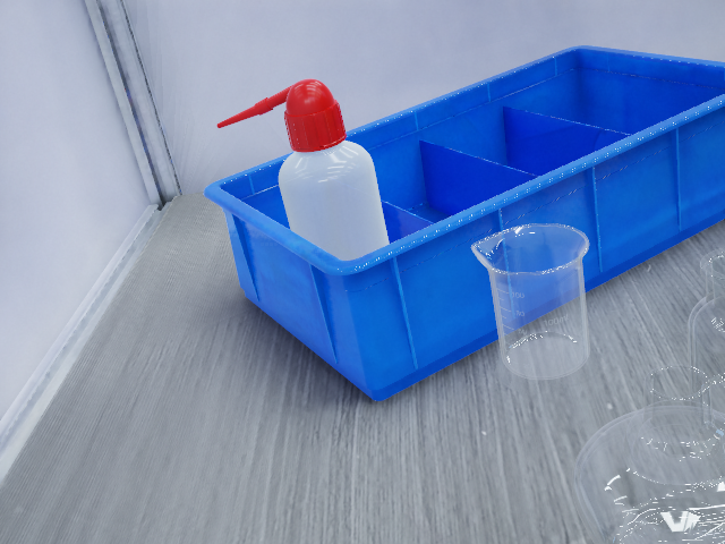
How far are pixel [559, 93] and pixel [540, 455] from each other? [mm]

391 millimetres.

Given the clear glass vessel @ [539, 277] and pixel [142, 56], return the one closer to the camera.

The clear glass vessel @ [539, 277].

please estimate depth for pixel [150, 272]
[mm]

695 millimetres.

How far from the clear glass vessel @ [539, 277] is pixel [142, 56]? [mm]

551 millimetres.

